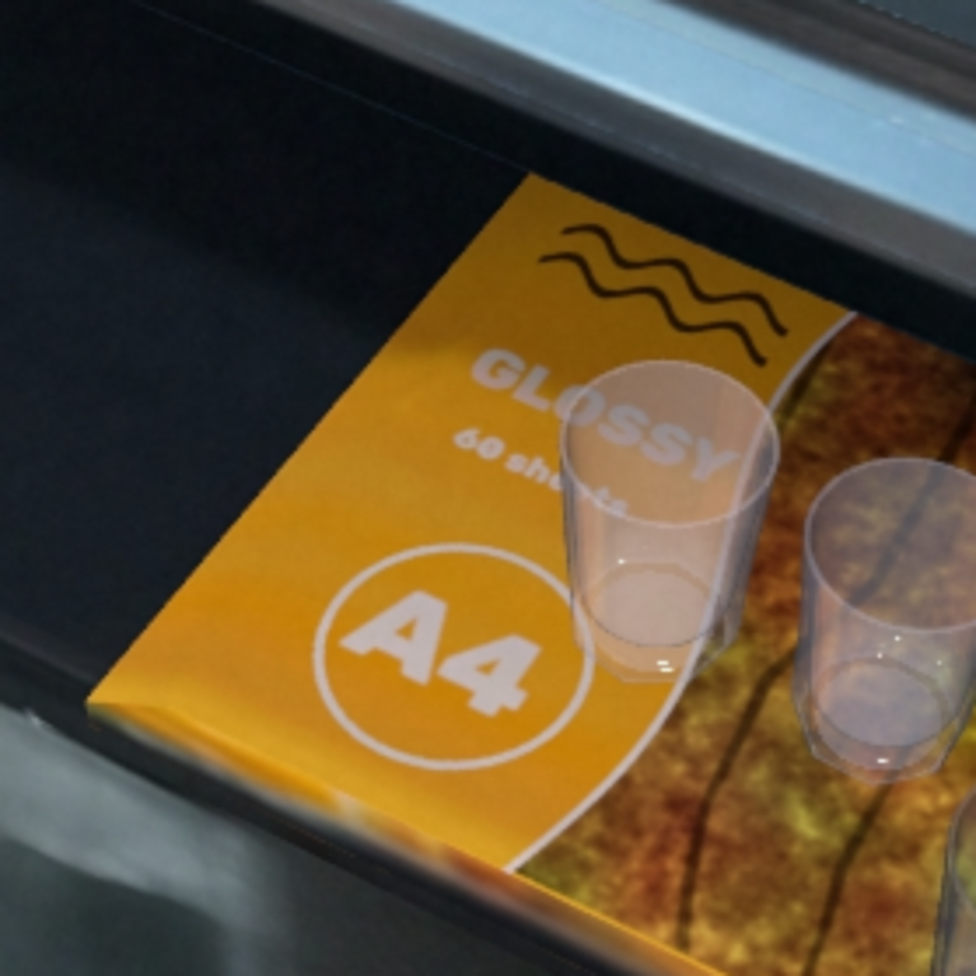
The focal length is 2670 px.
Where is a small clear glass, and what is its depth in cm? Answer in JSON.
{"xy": [890, 655], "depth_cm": 59.6}
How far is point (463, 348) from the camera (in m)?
0.721
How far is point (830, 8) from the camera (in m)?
0.425
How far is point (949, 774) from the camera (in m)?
0.648
